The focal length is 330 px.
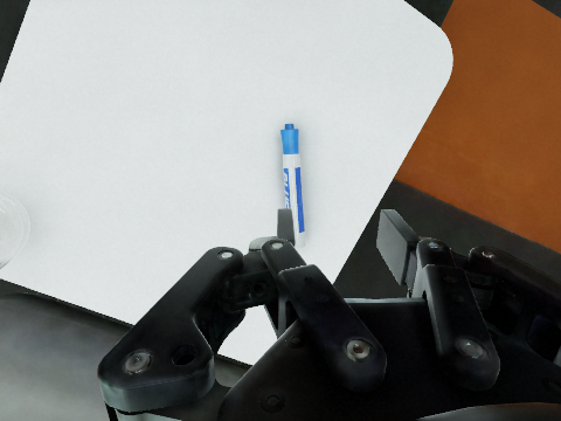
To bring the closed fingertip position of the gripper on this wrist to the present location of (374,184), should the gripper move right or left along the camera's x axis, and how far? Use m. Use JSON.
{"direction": "right", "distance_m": 0.070}

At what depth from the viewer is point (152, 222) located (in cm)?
32.8

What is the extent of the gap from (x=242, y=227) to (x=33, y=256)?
0.203 m

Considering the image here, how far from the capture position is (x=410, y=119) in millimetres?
320

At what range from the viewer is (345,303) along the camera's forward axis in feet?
0.276

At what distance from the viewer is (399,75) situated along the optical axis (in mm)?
310

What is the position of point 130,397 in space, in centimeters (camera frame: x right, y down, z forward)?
(-3.1, 3.9, 6.9)

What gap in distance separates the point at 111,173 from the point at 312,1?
24.4cm

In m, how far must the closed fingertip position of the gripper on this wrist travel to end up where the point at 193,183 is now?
0.192

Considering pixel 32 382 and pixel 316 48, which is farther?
pixel 32 382

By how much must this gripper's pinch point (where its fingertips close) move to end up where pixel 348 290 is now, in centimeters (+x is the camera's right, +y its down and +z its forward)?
(19.6, 25.3, 87.6)

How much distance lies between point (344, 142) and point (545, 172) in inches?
40.80

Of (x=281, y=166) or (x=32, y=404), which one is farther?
(x=32, y=404)

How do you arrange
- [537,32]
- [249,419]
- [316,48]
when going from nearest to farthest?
[249,419]
[316,48]
[537,32]

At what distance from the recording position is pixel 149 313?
8.8 cm

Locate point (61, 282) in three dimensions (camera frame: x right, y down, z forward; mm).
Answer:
(-217, 71, 336)

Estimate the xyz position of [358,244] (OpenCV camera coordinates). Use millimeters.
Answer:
(248, 108, 1013)

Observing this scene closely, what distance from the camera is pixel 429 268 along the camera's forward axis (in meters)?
0.100

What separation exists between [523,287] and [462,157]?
101.1cm

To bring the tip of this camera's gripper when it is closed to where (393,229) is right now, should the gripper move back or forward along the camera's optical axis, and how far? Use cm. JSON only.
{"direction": "back", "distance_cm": 2.4}

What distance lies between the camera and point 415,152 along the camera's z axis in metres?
0.959

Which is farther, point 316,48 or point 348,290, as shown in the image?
point 348,290

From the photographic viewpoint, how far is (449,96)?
3.047 ft

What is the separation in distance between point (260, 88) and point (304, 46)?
0.056 m

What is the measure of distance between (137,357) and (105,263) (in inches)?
11.69

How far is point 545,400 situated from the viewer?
65mm

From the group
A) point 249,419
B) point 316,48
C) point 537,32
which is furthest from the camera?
point 537,32
